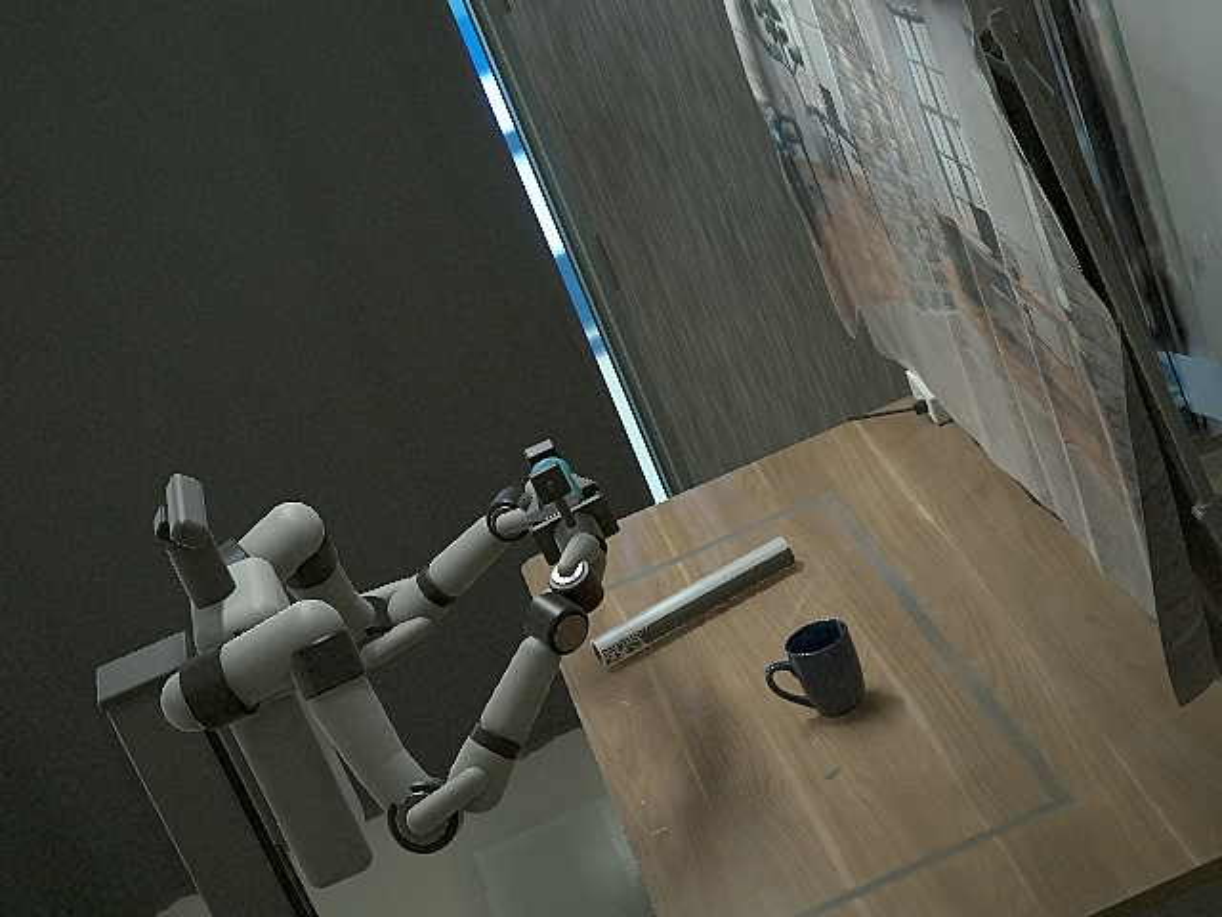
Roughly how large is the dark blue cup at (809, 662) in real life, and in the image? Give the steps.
True span ≈ 12.1 cm
Edge pixels: (798, 629), (830, 718)
Span in pixels = √((830 − 798)² + (718 − 629)²) = 95 px
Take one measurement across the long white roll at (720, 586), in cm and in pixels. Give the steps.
True span ≈ 31.9 cm
Edge pixels: (596, 655), (790, 548)
Span in pixels = √((790 − 596)² + (655 − 548)²) = 222 px
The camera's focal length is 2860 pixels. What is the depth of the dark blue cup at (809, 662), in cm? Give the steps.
Depth = focal length × true span / span in pixels = 2860 × 12.1 / 95 = 364.3 cm
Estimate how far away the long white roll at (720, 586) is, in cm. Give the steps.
Depth = focal length × true span / span in pixels = 2860 × 31.9 / 222 = 411.0 cm
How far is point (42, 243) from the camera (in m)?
5.252
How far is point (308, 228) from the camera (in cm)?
531.1
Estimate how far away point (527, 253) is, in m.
5.415
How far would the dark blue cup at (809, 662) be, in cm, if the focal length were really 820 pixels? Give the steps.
Depth = focal length × true span / span in pixels = 820 × 12.1 / 95 = 104.4 cm
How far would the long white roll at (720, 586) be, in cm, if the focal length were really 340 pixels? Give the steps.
Depth = focal length × true span / span in pixels = 340 × 31.9 / 222 = 48.9 cm
